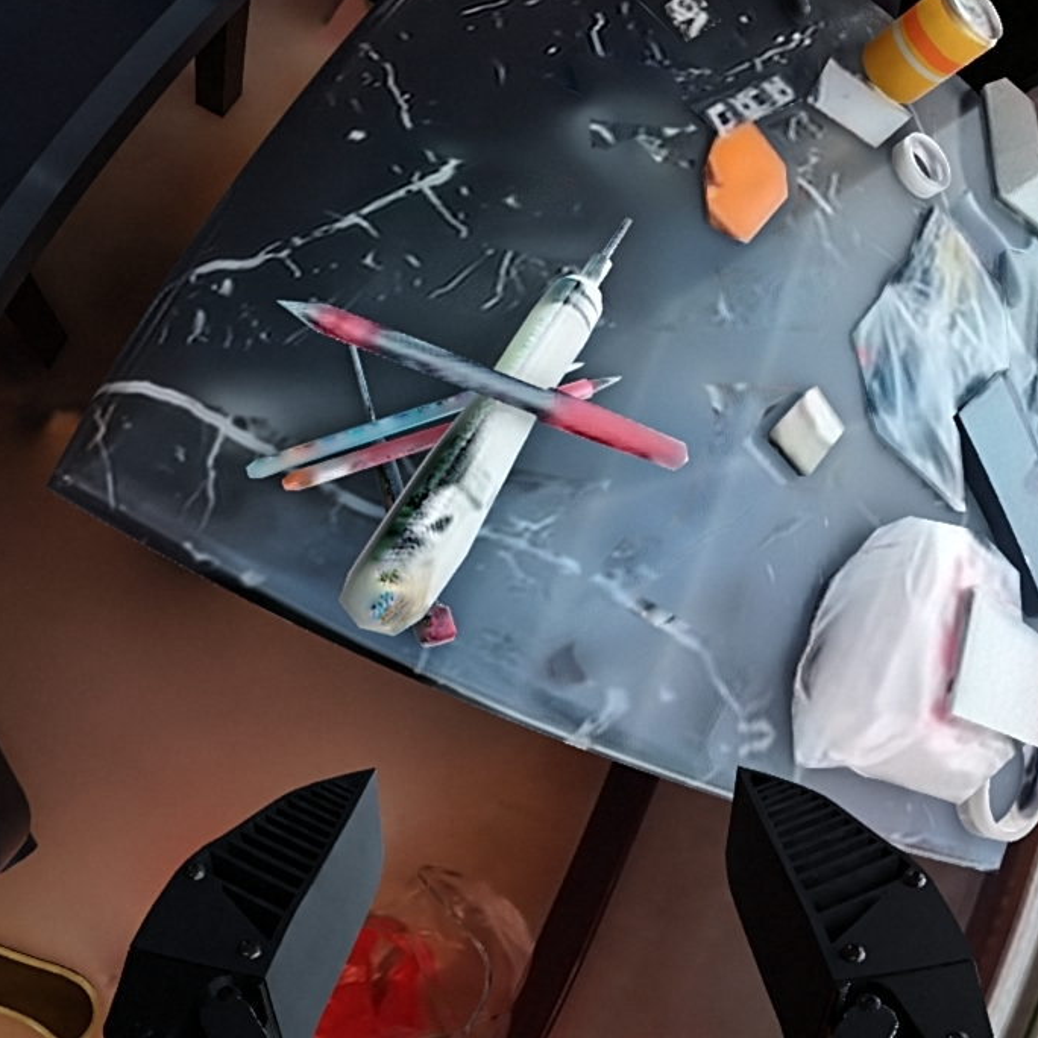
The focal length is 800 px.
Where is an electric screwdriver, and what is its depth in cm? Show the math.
Position in the image: (466, 481)
Opposite edges: (402, 491), (473, 538)
Apparent size = √((473 − 402)² + (538 − 491)²) = 85 px
Real size ≈ 3.1 cm
Distance = focal length × real size / apparent size = 800 × 3.1 / 85 = 29.2 cm
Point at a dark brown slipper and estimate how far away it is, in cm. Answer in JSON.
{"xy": [28, 981], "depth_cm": 59.0}
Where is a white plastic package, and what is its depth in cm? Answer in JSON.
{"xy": [876, 718], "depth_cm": 33.1}
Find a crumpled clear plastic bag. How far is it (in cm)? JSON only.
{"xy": [949, 333], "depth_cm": 44.9}
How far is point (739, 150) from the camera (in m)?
0.430
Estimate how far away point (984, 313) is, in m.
0.467
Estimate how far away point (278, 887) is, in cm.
10.7
